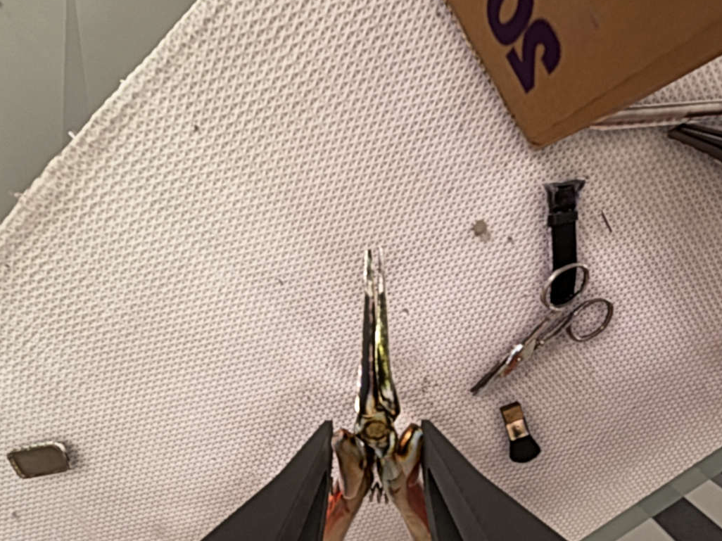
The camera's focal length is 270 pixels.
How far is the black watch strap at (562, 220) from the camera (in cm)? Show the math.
Real size ≈ 4.1 cm
Edges: (559, 267), (565, 180)
Size in pixels = √((565 - 559)² + (267 - 180)²) = 87 px
Distance = focal length · real size / size in pixels = 270 · 4.1 / 87 = 12.7 cm
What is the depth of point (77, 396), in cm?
14.1
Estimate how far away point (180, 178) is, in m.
0.120
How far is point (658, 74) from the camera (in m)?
0.067
